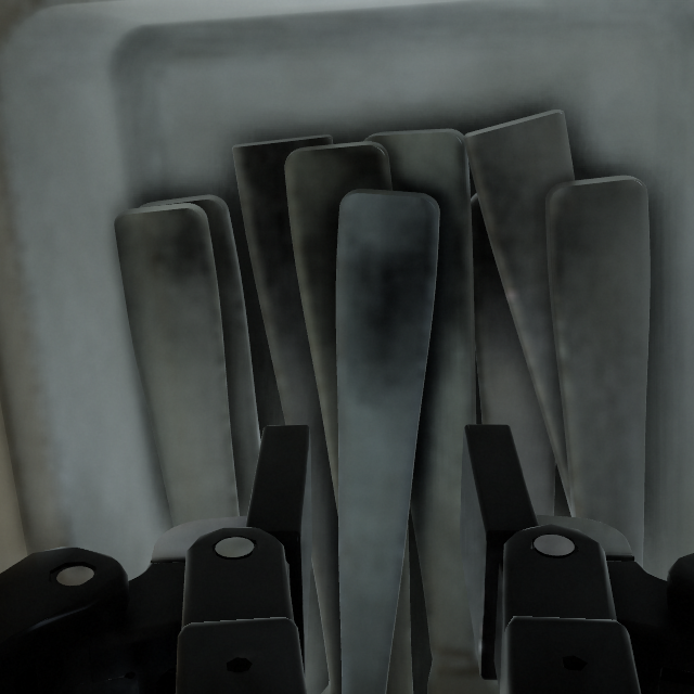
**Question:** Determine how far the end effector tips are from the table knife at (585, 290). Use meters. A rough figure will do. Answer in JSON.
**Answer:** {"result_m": 0.05}

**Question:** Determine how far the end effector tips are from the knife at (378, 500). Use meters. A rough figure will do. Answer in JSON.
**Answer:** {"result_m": 0.04}

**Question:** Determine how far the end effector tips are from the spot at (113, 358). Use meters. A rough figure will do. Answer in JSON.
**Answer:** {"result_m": 0.06}

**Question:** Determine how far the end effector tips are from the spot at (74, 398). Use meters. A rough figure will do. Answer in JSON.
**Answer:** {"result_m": 0.05}

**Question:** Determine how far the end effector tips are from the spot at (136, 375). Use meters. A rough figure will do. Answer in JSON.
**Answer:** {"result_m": 0.06}

